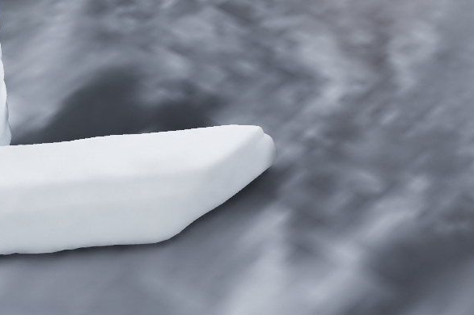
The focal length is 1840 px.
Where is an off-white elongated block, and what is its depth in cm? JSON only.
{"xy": [49, 181], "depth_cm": 74.2}
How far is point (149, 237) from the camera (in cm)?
75.9
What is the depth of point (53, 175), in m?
0.744
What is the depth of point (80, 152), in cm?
75.6
